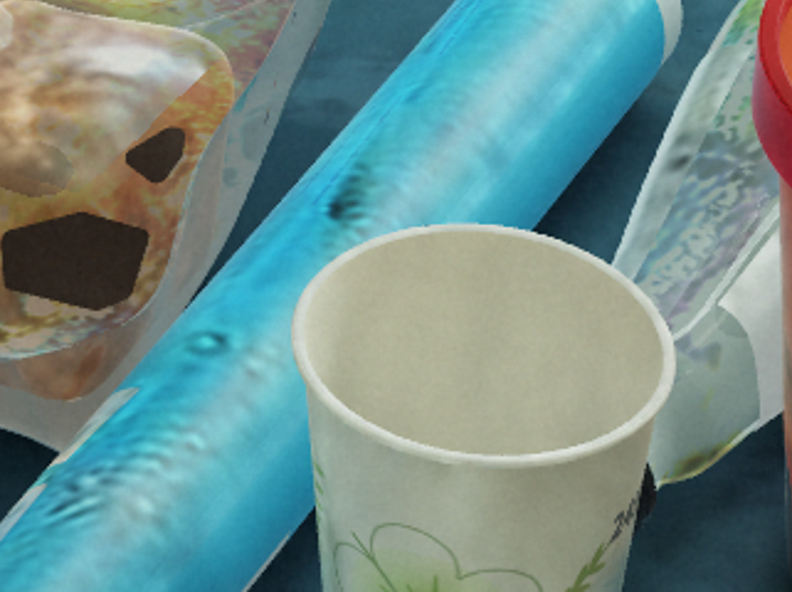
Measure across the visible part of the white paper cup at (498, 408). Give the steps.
True span ≈ 6.5 cm
Opposite edges: (308, 408), (661, 408)
Apparent span = 661 - 308 = 353 px
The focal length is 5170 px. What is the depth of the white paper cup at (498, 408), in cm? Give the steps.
Distance from the camera = focal length × true span / apparent span = 5170 × 6.5 / 353 = 95.2 cm
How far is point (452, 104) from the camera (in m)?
1.098
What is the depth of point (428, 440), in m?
1.012
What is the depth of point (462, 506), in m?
0.942
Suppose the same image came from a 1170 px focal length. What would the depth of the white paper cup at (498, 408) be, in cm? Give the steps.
Distance from the camera = focal length × true span / apparent span = 1170 × 6.5 / 353 = 21.5 cm
